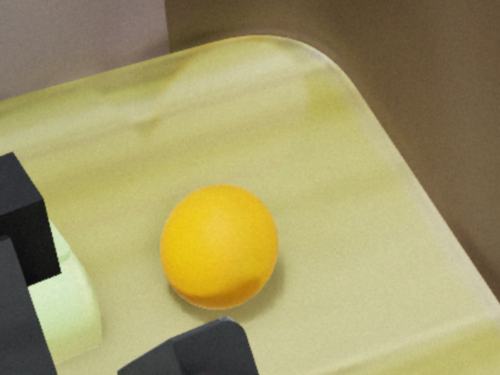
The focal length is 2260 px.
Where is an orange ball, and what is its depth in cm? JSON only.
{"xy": [220, 248], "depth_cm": 82.4}
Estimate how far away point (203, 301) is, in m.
0.836
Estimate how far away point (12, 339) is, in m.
0.545
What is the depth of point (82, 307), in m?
0.831
